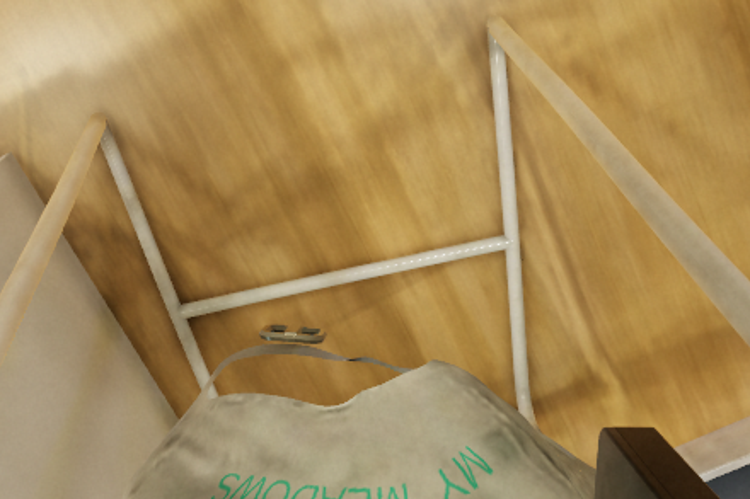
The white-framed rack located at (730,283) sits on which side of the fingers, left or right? Right.
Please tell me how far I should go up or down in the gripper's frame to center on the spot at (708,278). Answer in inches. Down: 2.3 in.
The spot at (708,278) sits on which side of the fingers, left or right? Right.
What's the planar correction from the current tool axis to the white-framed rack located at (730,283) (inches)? Right: 8.6 in / down: 2.2 in.
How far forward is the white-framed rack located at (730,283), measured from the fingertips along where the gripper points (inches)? Approximately 14.5 in.
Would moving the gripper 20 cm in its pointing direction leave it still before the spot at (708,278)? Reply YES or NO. YES.
